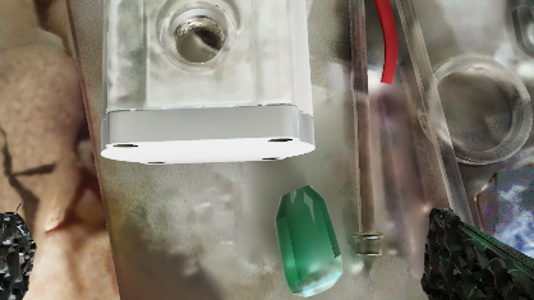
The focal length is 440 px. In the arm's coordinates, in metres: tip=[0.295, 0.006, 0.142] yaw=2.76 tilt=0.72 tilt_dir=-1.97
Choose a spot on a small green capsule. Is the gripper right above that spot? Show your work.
Small green capsule: pixel (320, 267)
Going straight down, the gripper lands at: (226, 220)
Error right in the picture ≈ 0.046 m
Error up in the picture ≈ -0.023 m
Picture right, in the arm's axes = (cos(yaw), sin(yaw)) = (cos(2.76), sin(2.76)) = (-0.928, 0.372)
Picture up, in the arm's axes = (-sin(yaw), cos(yaw)) = (-0.372, -0.928)
Move = error right * picture right + error up * picture up = 0.046 * (-0.928, 0.372) + (-0.023) * (-0.372, -0.928) = (-0.034, 0.038) m
Target = tip + move = (0.295, 0.006) + (-0.034, 0.038) = (0.261, 0.044) m
Length of the move = sqrt((-0.034)^2 + 0.038^2) = 0.051 m
Lined up (within 0.02 m)? 0.051 >= 0.02, so no
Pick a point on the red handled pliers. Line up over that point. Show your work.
Red handled pliers: pixel (386, 9)
Going straight down, the gripper lands at: (226, 220)
Error right in the picture ≈ 0.096 m
Error up in the picture ≈ 0.125 m
Picture right, in the arm's axes = (cos(yaw), sin(yaw)) = (cos(2.76), sin(2.76)) = (-0.928, 0.372)
Picture up, in the arm's axes = (-sin(yaw), cos(yaw)) = (-0.372, -0.928)
Move = error right * picture right + error up * picture up = 0.096 * (-0.928, 0.372) + 0.125 * (-0.372, -0.928) = (-0.136, -0.080) m
Target = tip + move = (0.295, 0.006) + (-0.136, -0.080) = (0.159, -0.074) m
Length of the move = sqrt((-0.136)^2 + (-0.080)^2) = 0.158 m
Lined up to begin with (within 0.02 m)? 0.158 >= 0.02, so no
